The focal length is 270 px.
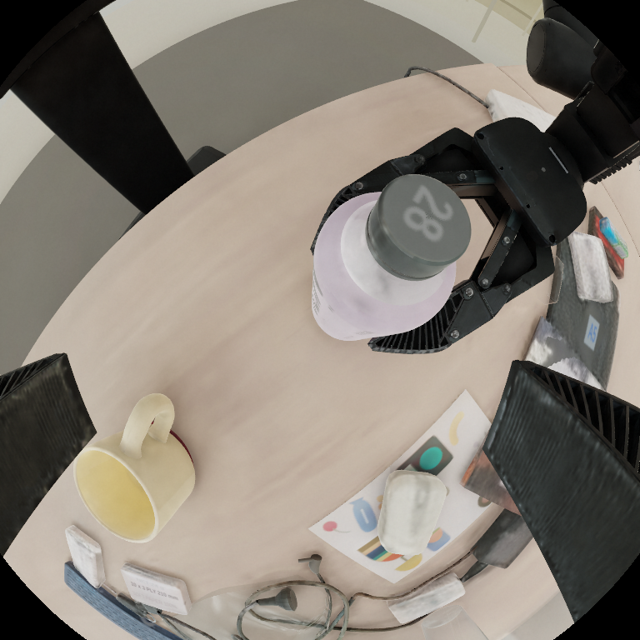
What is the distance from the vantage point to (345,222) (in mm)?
98

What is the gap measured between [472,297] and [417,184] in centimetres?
8.7

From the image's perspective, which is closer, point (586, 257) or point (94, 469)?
point (94, 469)

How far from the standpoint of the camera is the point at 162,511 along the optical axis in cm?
14.8

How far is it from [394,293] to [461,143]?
0.393ft

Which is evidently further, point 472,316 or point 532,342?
point 532,342

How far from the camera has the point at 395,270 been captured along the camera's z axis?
0.262 ft

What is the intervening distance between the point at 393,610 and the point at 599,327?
482 millimetres

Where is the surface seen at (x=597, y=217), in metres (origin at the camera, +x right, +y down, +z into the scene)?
(0.475, -0.176, 0.267)

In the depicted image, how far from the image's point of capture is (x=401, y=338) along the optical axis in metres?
0.145

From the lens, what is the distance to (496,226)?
144mm

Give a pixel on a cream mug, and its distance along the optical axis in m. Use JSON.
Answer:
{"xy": [135, 509], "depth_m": 0.178}

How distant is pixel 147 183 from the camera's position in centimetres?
42.3

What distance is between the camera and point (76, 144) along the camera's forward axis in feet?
0.747

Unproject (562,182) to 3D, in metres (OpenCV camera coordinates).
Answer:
(0.136, -0.077, 0.095)

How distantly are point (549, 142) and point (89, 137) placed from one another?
532 mm

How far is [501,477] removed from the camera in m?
0.046

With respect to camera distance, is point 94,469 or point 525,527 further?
point 525,527
